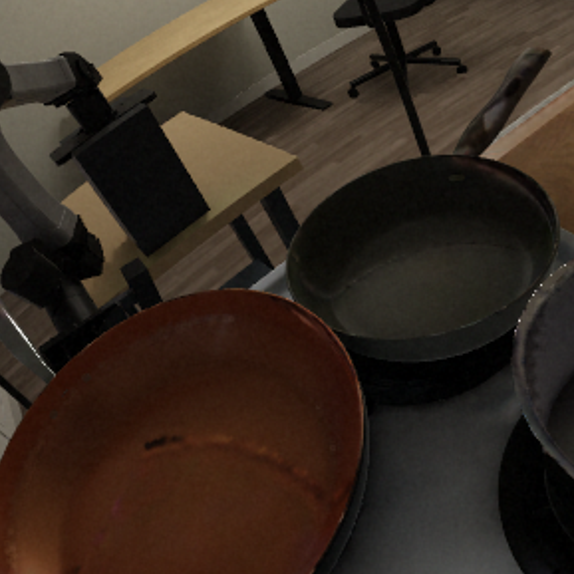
The distance between the lens and the grey frying pan near (420,233) is 19 in.
Between the surface at (273,255) and the surface at (62,398), the lens is nearest to the surface at (62,398).
Of the surface at (285,175) and the surface at (511,269), the one in front from the camera's view is the surface at (511,269).
The distance from the camera to the surface at (318,573) is 10 in.
From the viewpoint of this photo, the surface at (40,233) is 26 in away.
The camera sees the surface at (140,569) at a depth of 14 in.
